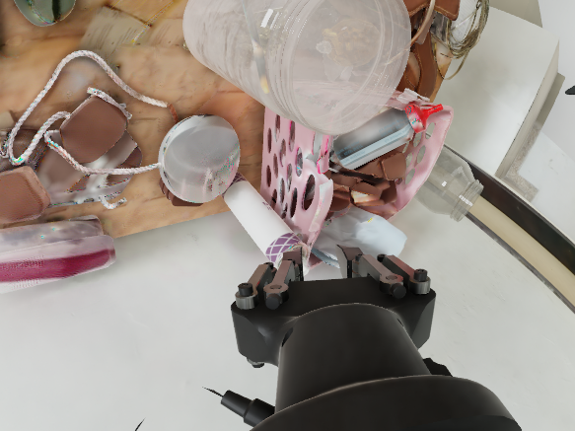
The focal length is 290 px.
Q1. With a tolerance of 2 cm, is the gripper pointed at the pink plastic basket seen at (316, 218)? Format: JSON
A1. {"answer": true}

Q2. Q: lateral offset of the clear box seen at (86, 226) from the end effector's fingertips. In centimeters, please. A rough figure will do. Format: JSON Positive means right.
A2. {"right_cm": -28}

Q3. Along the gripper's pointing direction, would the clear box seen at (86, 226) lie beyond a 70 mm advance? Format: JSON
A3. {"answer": false}

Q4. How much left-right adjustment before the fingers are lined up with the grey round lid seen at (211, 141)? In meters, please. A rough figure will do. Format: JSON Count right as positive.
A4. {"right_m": -0.12}

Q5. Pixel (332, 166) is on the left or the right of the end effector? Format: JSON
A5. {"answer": "right"}

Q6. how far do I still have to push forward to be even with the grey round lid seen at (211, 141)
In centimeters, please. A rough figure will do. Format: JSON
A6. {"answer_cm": 12}

